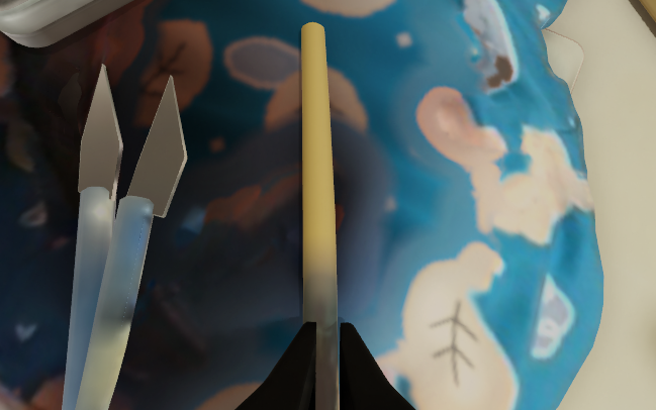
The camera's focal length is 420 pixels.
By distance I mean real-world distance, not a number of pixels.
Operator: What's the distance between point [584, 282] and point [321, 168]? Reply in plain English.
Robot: 9.1 cm
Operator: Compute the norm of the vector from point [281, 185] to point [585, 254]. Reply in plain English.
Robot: approx 9.9 cm
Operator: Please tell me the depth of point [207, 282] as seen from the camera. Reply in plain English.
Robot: It's about 12.0 cm away.
